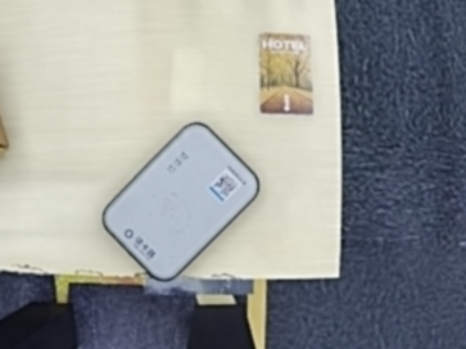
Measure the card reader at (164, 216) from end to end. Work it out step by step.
Actual size ≈ 13.3 cm
Endpoints: (128, 253), (232, 150)
Size in the image = √((232 − 128)² + (253 − 150)²) = 146 px
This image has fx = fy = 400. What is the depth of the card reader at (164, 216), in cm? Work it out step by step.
Depth = focal length × actual size ÷ size in the image = 400 × 13.3 ÷ 146 = 36.4 cm
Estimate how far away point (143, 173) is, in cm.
35.8
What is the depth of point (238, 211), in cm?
36.3
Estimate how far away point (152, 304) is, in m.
1.11
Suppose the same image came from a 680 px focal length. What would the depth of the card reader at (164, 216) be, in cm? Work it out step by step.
Depth = focal length × actual size ÷ size in the image = 680 × 13.3 ÷ 146 = 61.9 cm
